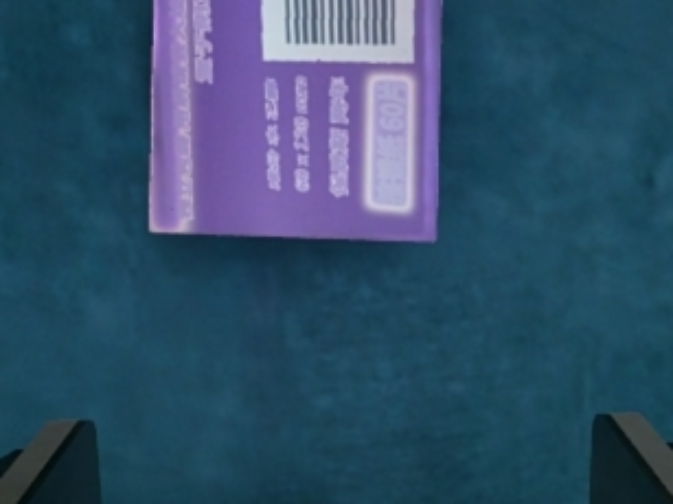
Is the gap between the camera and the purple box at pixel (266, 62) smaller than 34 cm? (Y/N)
Y
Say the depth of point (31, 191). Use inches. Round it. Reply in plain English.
The distance from the camera to point (31, 191) is 9 in.
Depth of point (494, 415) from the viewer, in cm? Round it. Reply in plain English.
In camera coordinates, point (494, 415) has a depth of 25 cm.
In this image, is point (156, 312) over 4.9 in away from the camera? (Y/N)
Y
